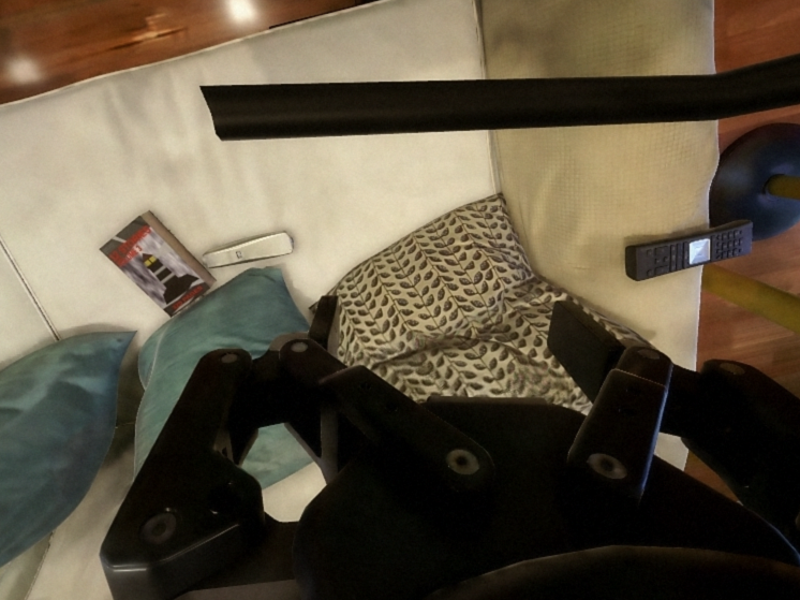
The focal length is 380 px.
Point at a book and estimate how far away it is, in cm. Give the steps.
Position in the image: (139, 246)
Edges: (137, 285), (180, 242)
Apparent size = sqrt((180 - 137)^2 + (285 - 242)^2) = 61 px
Real size ≈ 11.1 cm
Depth = focal length * real size / apparent size = 380 * 11.1 / 61 = 69.1 cm
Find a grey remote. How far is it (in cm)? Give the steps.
Position in the image: (209, 259)
Edges: (201, 259), (293, 240)
Apparent size = sqrt((293 - 201)^2 + (259 - 240)^2) = 94 px
Real size ≈ 17.0 cm
Depth = focal length * real size / apparent size = 380 * 17.0 / 94 = 68.7 cm
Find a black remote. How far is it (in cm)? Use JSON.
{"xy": [675, 254], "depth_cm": 50.8}
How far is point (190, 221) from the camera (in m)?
0.688
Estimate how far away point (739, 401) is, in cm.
9.6
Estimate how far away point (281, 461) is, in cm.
59.8
